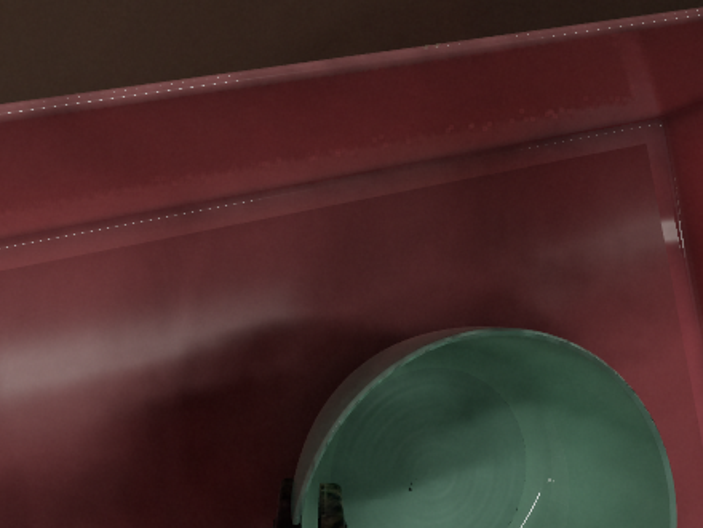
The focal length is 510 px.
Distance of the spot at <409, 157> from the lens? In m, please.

Estimated at 0.182 m.

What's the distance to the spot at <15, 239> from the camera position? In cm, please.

That's 15.9 cm.

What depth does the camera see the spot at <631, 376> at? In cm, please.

Roughly 22.3 cm from the viewpoint.

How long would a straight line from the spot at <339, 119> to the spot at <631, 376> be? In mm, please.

Approximately 180 mm.

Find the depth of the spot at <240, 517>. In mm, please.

The depth is 181 mm.

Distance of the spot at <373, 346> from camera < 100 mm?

nope

